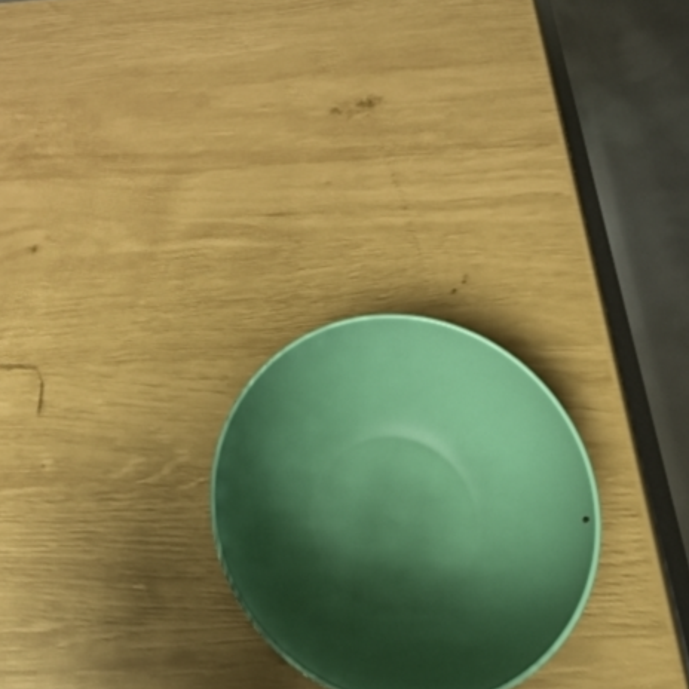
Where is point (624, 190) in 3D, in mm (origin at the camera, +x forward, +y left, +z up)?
(483, -147, 84)

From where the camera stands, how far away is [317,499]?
417mm

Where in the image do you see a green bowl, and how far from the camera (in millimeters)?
(370, 464), 422 millimeters

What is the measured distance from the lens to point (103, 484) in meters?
0.424

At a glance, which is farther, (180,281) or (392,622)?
(180,281)

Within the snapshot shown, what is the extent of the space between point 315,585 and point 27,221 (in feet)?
0.823

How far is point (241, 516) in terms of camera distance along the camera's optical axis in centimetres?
38.1

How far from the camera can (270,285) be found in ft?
1.502

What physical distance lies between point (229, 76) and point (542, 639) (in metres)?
0.337

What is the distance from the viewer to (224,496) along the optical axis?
0.366 metres

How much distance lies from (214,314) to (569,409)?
0.177m

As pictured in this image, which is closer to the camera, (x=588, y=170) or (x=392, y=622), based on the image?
(x=392, y=622)

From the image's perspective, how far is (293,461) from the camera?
414 mm

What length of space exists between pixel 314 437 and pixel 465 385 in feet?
0.242

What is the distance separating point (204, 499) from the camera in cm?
42.2

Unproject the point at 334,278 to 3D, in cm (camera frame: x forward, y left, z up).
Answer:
(45.9, 0.6, 3.5)

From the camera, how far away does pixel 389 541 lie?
41.2 centimetres
